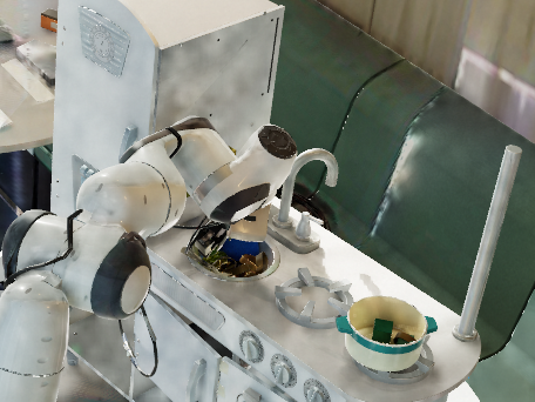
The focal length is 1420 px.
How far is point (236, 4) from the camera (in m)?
2.462
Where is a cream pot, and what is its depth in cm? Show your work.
Pixel: (361, 308)
Endpoints: (349, 309), (419, 355)
Apparent size = sqrt((419 - 349)^2 + (355 - 309)^2) = 84 px
Actual size: about 13.0 cm
Depth = focal length * actual size / apparent size = 1420 * 13.0 / 84 = 219.8 cm
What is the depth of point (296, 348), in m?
2.287
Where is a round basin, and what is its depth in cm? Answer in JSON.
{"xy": [273, 252], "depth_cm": 250.1}
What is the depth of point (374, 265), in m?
2.494
